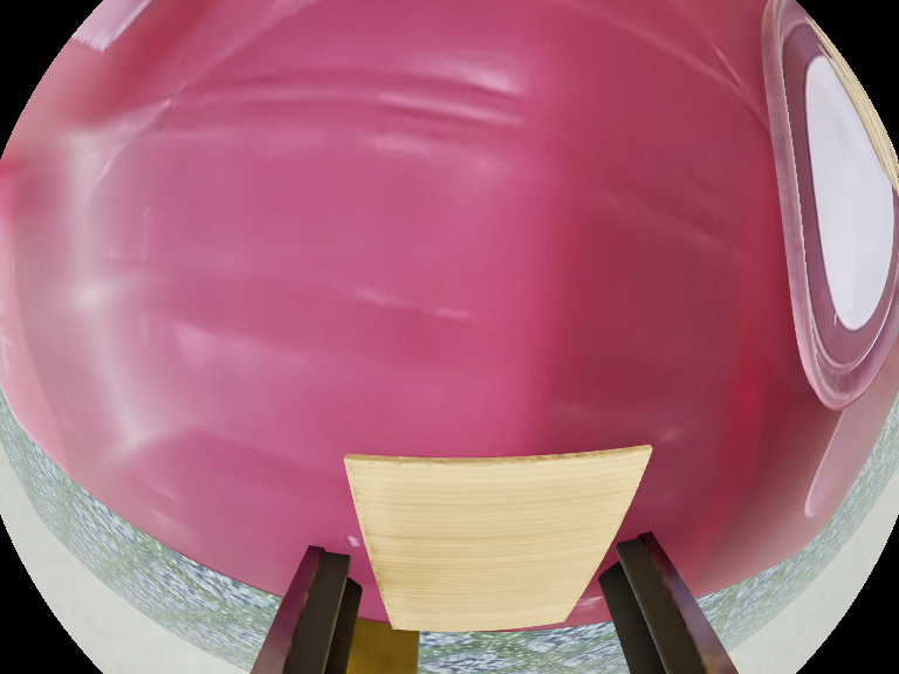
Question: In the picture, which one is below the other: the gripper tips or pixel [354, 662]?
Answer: pixel [354, 662]

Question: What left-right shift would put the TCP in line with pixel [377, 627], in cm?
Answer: left 8.7

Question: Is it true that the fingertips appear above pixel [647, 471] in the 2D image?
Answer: no

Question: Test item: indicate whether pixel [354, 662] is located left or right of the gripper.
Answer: left

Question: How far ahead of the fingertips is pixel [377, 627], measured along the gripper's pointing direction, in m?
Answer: 0.087

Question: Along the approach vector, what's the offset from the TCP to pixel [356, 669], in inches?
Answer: 1.2

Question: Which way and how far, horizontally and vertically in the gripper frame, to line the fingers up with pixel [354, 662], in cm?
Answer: left 10.4, down 28.1

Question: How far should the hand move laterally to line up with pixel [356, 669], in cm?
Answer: left 10.1

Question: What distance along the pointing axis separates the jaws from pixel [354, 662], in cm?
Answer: 3.8

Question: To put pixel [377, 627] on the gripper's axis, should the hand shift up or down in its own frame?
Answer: down

